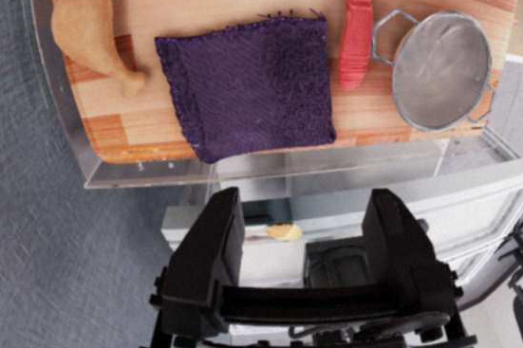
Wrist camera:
Query: Is the gripper currently to the right of the purple napkin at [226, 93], so that it must move left?
Result: yes
Query: In this picture, how far from the camera is the purple napkin?
Result: 17.7 cm
Query: Which is nearer the gripper: the silver metal container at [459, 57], or the chicken?
Result: the chicken
Query: Must the end effector translate rightward to align with the point at [142, 13]?
Result: no
